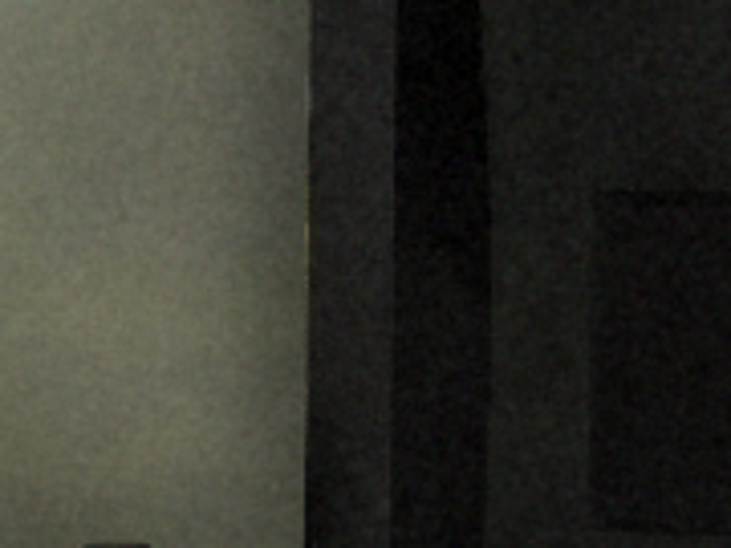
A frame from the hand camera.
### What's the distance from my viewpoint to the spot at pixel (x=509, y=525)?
104 mm.

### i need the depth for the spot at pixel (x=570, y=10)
101 mm.

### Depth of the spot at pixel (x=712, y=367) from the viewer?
100 mm.

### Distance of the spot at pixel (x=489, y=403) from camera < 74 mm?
No.

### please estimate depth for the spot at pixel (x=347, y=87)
105 mm.

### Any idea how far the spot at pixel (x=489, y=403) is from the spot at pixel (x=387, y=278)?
10 mm.

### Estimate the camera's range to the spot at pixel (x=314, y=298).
107 mm.

